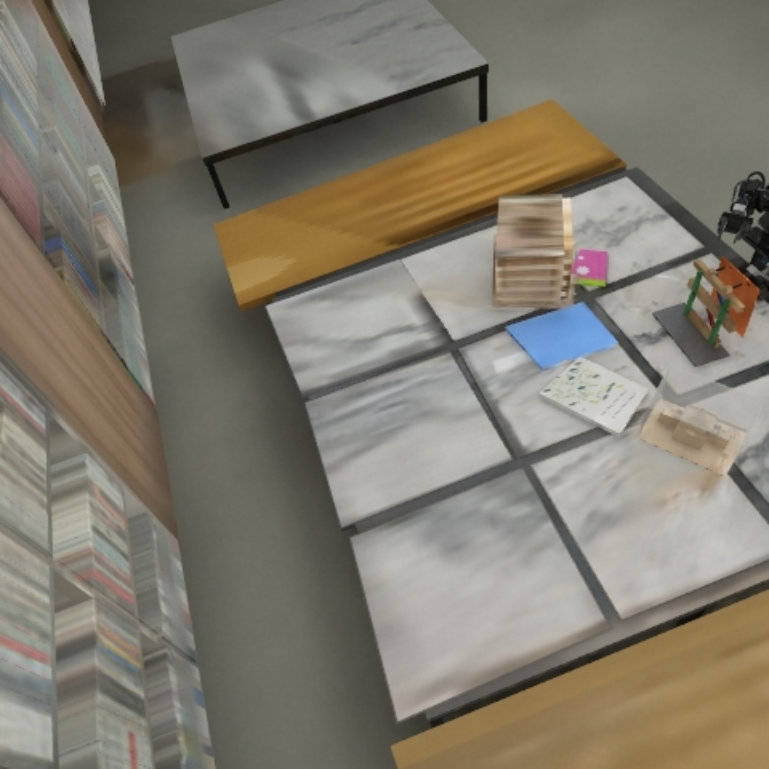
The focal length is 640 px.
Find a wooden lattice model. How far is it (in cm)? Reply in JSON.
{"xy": [526, 244], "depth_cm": 239.5}
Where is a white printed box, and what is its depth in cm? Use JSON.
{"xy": [612, 407], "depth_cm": 219.3}
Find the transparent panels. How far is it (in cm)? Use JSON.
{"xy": [700, 422], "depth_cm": 192.8}
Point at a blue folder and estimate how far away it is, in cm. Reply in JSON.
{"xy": [558, 342], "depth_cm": 240.9}
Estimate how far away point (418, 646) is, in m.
1.855
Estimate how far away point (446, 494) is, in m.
2.131
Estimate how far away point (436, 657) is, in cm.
182.9
